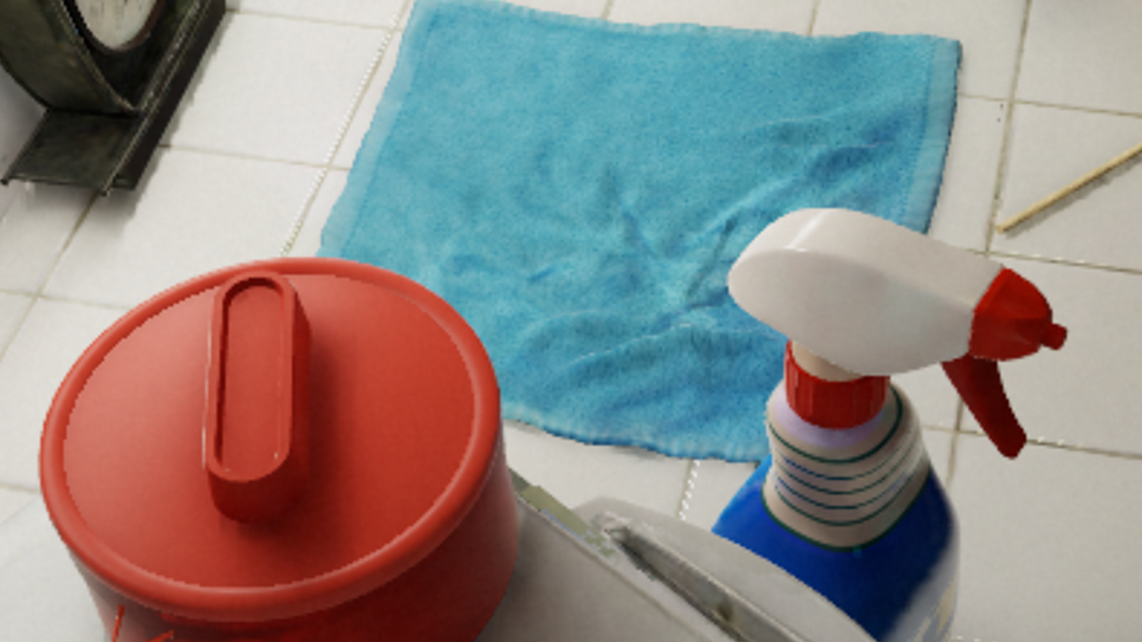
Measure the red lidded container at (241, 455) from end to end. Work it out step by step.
Actual size: about 12.2 cm
Edge pixels: (46, 514), (494, 364)
Size in pixels = sqrt((494 - 46)^2 + (514 - 364)^2) = 472 px
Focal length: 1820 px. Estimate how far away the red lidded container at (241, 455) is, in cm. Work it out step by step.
Depth = focal length * actual size / size in pixels = 1820 * 12.2 / 472 = 47.0 cm
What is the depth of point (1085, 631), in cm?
73.2
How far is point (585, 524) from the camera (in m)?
0.532
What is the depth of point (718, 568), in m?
0.522
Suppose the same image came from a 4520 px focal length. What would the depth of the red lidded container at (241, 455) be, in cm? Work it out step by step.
Depth = focal length * actual size / size in pixels = 4520 * 12.2 / 472 = 116.8 cm
